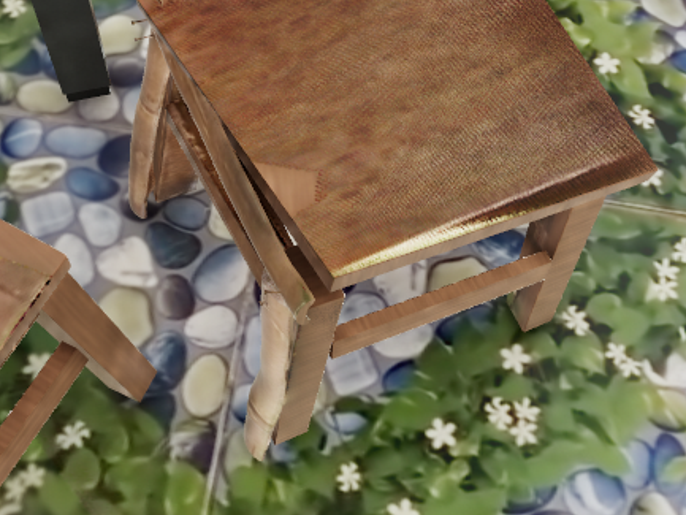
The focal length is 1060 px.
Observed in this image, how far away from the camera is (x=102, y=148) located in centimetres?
91.6

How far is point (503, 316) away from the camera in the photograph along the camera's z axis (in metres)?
0.876

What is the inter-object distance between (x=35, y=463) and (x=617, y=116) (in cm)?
49.3

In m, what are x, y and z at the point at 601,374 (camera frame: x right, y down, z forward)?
(0.207, 0.093, 0.861)

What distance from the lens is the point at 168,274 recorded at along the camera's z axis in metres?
0.874

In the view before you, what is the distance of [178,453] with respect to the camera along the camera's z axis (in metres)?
0.818

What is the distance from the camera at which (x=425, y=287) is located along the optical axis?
0.882 metres

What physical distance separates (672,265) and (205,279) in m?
0.394

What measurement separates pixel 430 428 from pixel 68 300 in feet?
1.035

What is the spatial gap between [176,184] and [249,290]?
0.345 ft

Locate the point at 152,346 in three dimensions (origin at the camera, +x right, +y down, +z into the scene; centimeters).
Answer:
(-15.1, 7.0, 84.9)

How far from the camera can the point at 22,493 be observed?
31.49 inches

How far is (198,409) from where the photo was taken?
32.75 inches

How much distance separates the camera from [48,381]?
2.308ft

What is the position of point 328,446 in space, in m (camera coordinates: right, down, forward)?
(-0.011, 0.144, 0.827)

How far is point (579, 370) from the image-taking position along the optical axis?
0.862m
